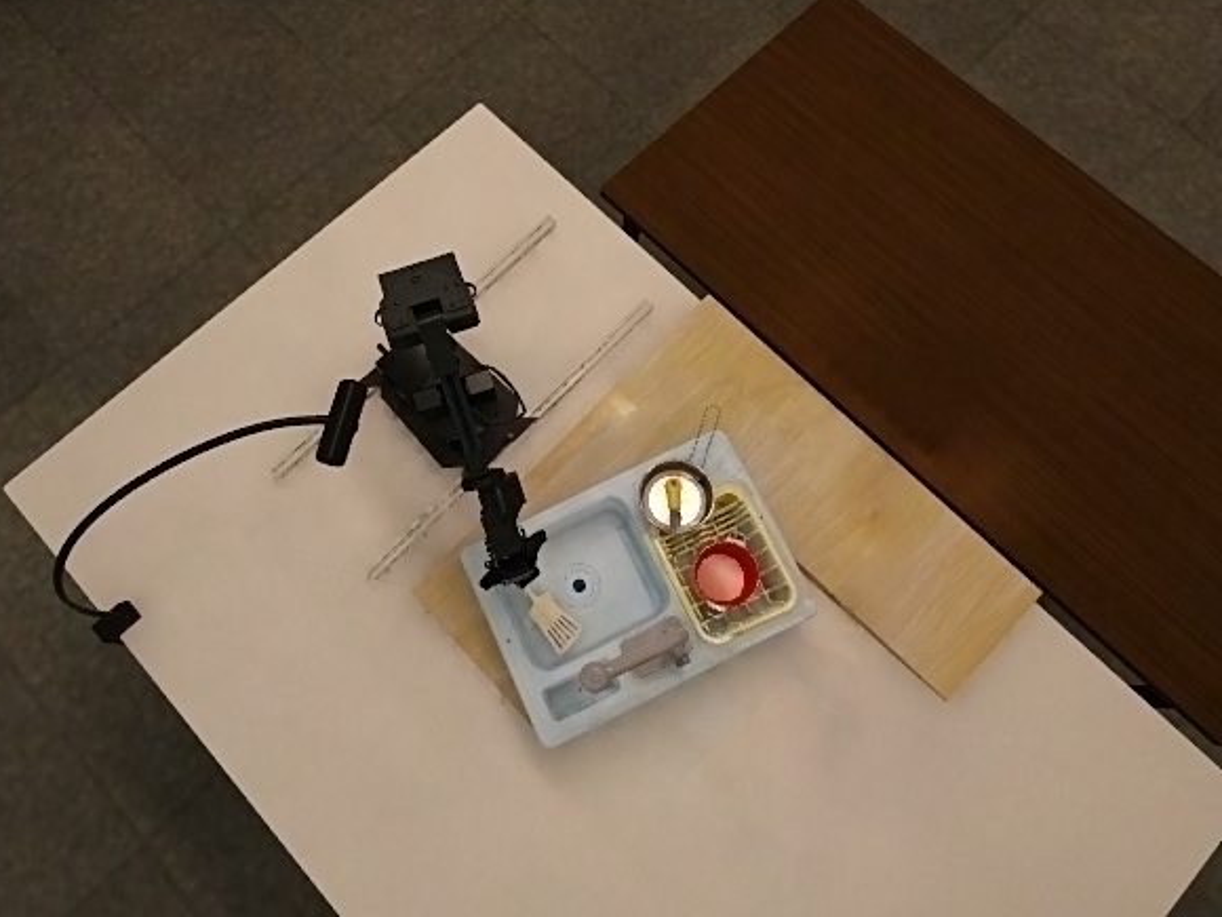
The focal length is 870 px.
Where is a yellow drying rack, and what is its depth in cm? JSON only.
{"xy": [723, 502], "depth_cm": 119.9}
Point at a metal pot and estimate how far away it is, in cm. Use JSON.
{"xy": [700, 494], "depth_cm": 115.7}
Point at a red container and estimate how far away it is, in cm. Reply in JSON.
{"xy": [719, 568], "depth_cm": 118.5}
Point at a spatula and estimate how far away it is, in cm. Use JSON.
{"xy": [553, 614], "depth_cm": 116.6}
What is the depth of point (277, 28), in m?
2.40
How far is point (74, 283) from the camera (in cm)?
217.8
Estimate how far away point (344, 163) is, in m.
2.28
